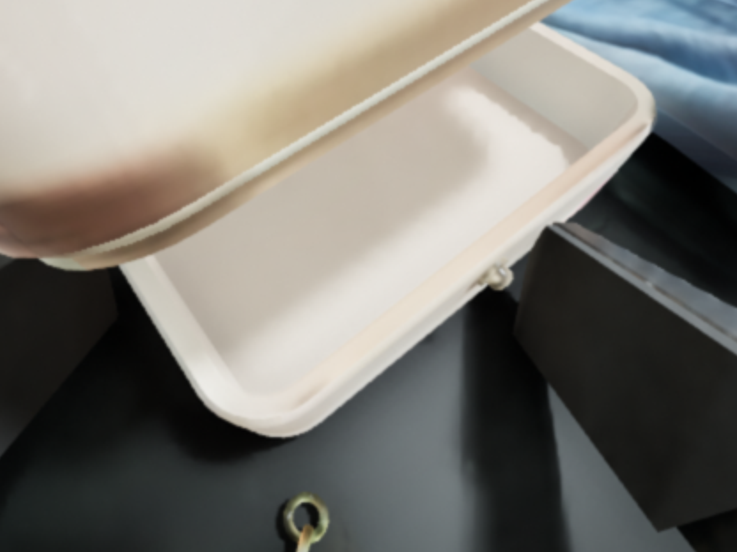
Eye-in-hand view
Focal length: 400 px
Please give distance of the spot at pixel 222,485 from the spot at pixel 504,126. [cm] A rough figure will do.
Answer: about 10 centimeters
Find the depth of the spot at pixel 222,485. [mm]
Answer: about 66 millimeters
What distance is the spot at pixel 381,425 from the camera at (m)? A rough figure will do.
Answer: about 0.08 meters
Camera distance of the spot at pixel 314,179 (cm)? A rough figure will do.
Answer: about 9 centimeters
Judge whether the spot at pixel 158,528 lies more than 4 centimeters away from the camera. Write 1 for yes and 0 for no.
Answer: 1
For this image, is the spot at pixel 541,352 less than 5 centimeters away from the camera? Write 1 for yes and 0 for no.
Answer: 0
